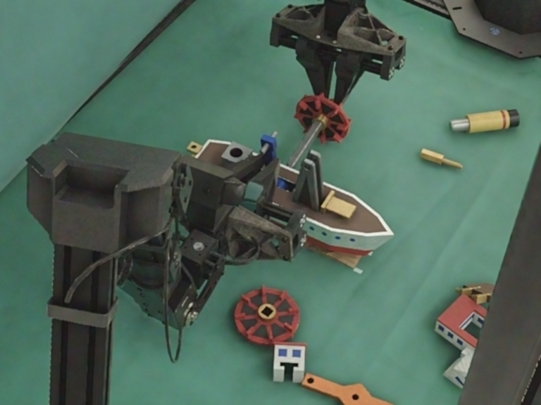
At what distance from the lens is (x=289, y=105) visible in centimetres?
135.4

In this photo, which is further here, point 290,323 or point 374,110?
point 374,110

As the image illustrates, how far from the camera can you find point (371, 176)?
1286mm

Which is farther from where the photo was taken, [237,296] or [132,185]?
[237,296]

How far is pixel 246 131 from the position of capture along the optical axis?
132.6cm

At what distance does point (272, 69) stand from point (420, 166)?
0.24m

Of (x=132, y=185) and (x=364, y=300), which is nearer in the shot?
(x=132, y=185)

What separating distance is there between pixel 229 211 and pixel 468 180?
1.107 feet

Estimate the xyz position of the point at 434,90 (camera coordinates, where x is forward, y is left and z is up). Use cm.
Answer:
(137.4, -20.6, 14.0)

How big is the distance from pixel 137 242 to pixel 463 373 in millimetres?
473

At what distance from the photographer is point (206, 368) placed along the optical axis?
112.3 cm

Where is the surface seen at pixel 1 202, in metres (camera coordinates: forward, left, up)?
(1.253, 0.307, 0.000)

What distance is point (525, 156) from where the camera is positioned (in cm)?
130.8

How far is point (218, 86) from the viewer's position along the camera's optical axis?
1372 mm

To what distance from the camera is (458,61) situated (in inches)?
55.27

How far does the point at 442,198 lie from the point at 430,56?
23.3 centimetres

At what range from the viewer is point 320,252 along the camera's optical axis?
1.21 meters
